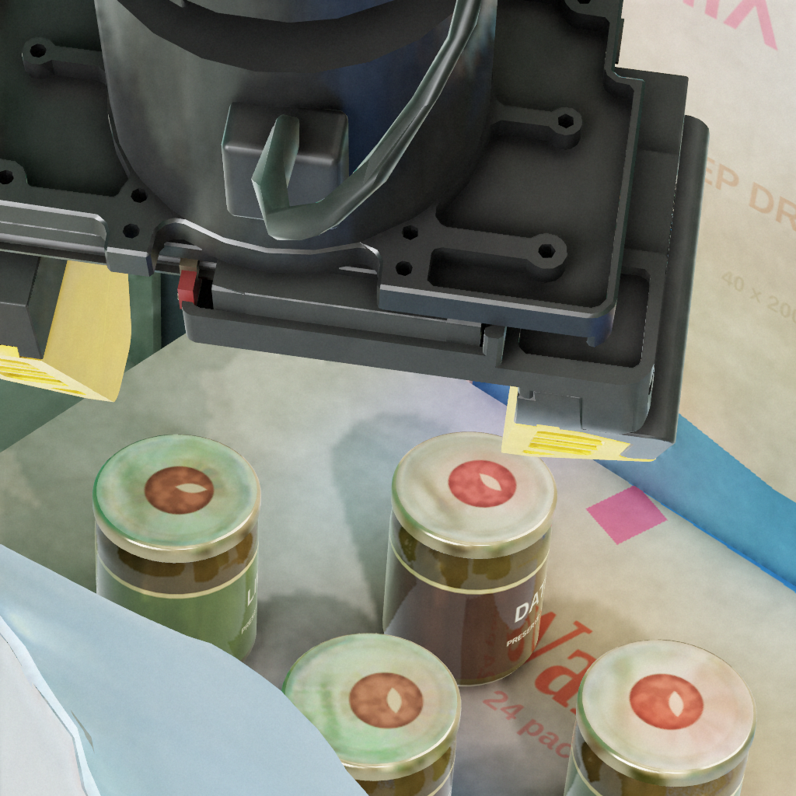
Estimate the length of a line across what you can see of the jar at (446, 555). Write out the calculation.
Actual size ≈ 4.7 cm
Opposite edges: (387, 550), (547, 566)
Size in pixels = √((547 - 387)² + (566 - 550)²) = 161 px
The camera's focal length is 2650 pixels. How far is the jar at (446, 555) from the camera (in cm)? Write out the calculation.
Distance from the camera = focal length · actual size / size in pixels = 2650 · 4.7 / 161 = 77.4 cm
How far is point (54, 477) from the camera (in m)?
0.859
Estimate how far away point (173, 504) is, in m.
0.764
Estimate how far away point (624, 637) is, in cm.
82.0
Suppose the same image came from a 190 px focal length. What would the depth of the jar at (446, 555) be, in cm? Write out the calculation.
Distance from the camera = focal length · actual size / size in pixels = 190 · 4.7 / 161 = 5.5 cm
